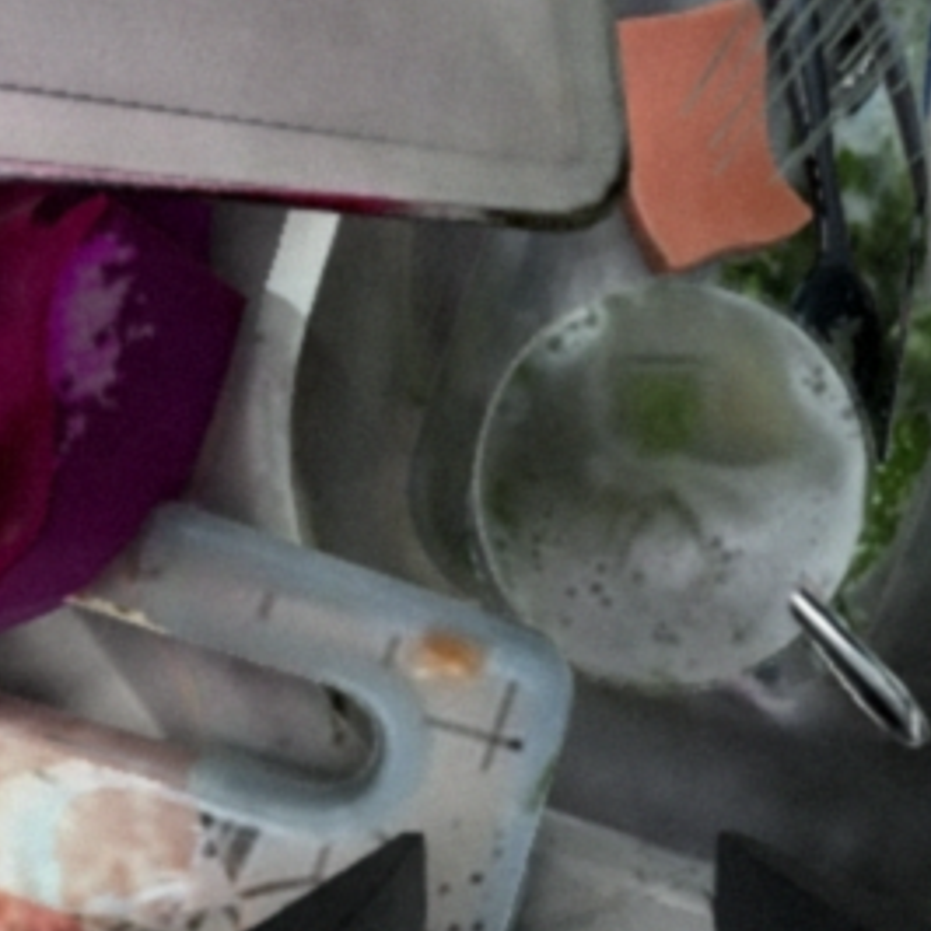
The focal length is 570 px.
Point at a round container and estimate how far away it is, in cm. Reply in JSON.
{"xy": [729, 435], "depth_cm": 24.3}
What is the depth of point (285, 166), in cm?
8.5
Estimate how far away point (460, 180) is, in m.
0.095
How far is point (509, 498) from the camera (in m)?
0.238
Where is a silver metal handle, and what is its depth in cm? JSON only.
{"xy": [820, 621], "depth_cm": 24.7}
